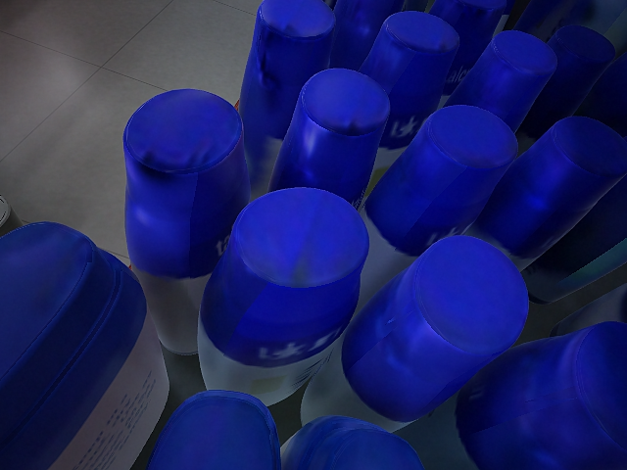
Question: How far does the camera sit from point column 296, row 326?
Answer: Maybe 3.6 inches.

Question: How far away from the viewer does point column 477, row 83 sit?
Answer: Around 6.0 inches.

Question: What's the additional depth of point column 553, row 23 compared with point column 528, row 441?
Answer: Estimated 5.9 inches.

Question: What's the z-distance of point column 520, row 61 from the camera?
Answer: Approximately 5.7 inches.

